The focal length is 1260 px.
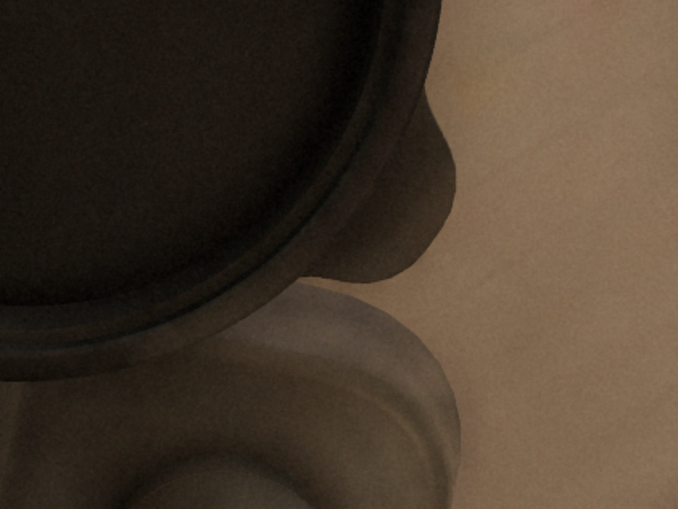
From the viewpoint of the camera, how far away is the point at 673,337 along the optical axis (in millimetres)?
169

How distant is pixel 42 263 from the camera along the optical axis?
10.4 cm

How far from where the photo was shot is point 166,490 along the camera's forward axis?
0.144 metres

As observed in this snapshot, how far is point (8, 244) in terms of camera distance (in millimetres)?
103

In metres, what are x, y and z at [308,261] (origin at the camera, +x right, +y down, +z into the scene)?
(-0.003, 0.001, 0.099)

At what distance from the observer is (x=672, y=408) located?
17.2 centimetres

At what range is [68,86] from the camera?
0.327 ft

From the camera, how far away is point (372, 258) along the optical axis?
4.01 inches

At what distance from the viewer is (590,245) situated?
163mm

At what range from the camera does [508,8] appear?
153 millimetres

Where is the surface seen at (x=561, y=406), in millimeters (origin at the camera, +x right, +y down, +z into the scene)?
(29, 20, 170)

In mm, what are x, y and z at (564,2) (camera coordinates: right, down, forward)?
(26, -30, 153)
